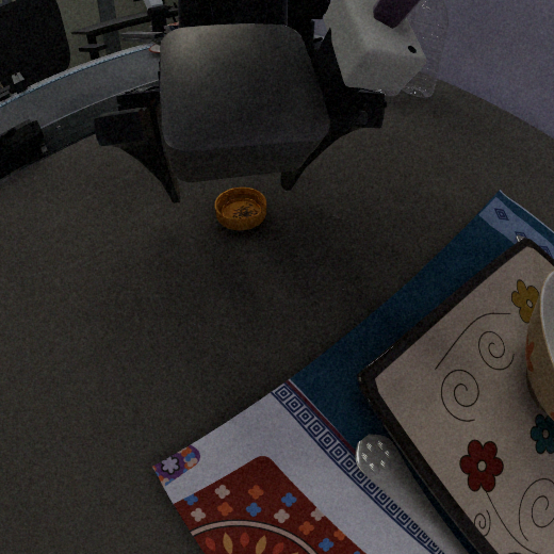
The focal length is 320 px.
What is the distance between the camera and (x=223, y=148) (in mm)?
68

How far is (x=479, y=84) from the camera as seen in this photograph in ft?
1.829

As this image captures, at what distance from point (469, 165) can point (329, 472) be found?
360mm

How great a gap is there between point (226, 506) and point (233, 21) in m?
0.221

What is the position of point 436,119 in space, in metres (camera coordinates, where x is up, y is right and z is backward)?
(0.232, 0.243, -0.403)

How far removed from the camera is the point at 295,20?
0.473 metres

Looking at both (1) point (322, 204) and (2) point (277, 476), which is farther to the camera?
(1) point (322, 204)

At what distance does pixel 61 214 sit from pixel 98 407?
0.193 m

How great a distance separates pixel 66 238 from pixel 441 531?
0.329 metres

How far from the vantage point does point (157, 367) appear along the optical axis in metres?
0.173

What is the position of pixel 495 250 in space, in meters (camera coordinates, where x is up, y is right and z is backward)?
(0.019, 0.187, -0.231)

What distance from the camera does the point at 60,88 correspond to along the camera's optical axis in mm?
504

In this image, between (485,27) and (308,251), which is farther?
(485,27)

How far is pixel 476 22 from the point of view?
0.462m

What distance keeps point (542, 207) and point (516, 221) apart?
86 millimetres

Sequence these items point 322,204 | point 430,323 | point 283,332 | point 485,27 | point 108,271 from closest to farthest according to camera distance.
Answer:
point 430,323
point 283,332
point 108,271
point 322,204
point 485,27

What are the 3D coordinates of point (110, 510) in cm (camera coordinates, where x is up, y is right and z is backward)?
(-12.2, -8.4, -11.9)

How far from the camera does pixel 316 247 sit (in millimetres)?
233

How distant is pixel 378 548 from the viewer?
11.2 centimetres

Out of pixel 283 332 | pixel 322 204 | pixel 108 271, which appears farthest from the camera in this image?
pixel 322 204

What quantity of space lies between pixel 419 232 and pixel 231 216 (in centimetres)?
15.4

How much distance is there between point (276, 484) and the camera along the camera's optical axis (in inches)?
5.24

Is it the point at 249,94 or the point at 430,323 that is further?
the point at 430,323
